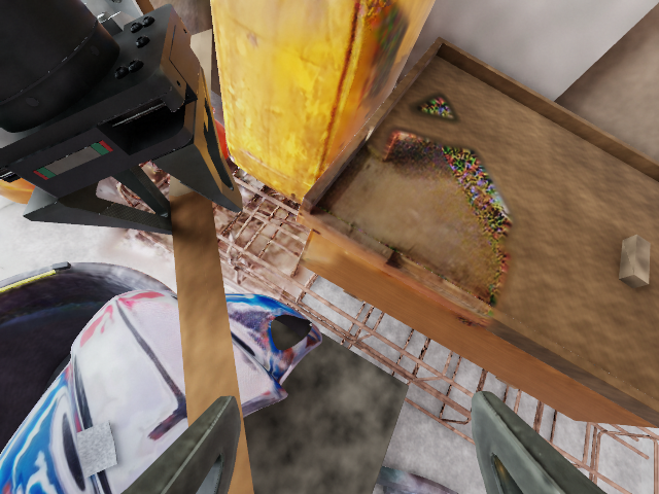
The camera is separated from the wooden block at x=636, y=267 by 36.7 cm.
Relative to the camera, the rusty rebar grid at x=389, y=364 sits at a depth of 60.9 cm.
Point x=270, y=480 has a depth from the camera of 42.0 cm.
